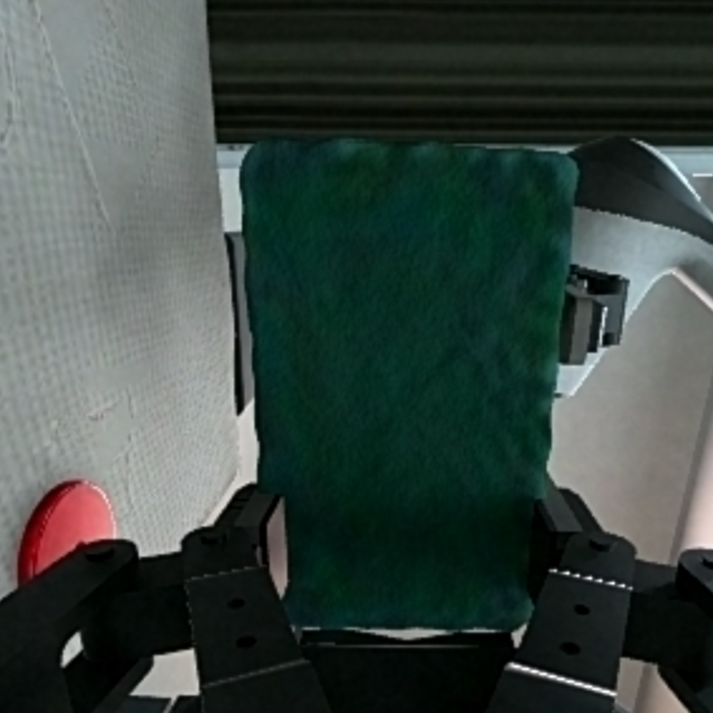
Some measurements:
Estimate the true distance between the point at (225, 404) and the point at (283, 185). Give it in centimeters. 62.9 centimeters.
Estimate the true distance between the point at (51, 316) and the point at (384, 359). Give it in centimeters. 33.0 centimeters.
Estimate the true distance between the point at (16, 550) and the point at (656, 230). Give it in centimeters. 42.5 centimeters.
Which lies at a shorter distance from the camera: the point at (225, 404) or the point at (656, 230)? The point at (656, 230).
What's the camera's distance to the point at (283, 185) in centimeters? 12.0 centimeters.
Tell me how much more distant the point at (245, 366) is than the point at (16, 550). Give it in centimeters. 121.1 centimeters.
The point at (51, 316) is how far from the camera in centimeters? 39.3 centimeters.
